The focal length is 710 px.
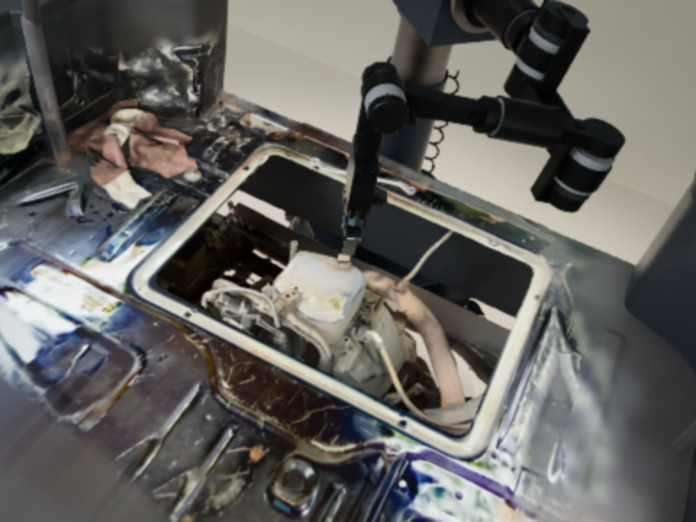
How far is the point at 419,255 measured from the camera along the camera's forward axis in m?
1.658

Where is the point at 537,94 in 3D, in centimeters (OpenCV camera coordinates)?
(34.2, -30.0, 128.8)

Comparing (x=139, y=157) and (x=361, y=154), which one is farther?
(x=139, y=157)

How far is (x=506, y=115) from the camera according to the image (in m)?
1.077

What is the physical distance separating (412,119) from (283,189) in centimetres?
73.6

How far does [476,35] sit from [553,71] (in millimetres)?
324

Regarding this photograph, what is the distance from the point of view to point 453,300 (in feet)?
7.257

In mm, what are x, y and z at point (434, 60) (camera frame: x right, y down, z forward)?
(202, -470, 1667)

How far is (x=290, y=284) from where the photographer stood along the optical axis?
1.335m

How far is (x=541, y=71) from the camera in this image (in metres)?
1.290

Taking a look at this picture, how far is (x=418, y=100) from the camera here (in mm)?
1080

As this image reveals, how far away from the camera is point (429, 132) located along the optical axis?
1849 millimetres

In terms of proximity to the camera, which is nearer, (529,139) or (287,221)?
(529,139)

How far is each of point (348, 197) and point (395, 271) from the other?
0.894 m

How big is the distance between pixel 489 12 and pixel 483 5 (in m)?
0.024

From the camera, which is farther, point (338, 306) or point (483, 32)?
point (483, 32)

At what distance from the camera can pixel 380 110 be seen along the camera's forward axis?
1008 mm
